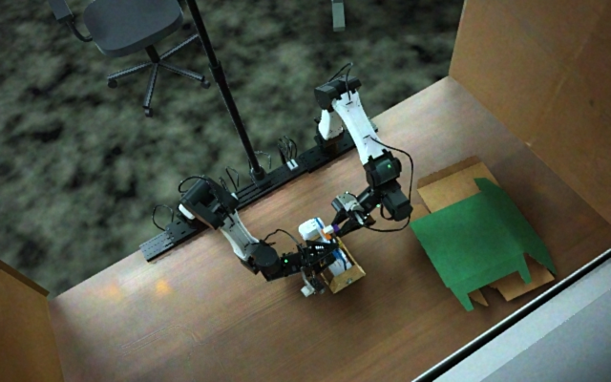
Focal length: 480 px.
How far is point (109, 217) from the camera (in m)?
2.495
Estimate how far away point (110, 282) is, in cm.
151.0
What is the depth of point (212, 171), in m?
2.566
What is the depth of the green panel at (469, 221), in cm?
146.3
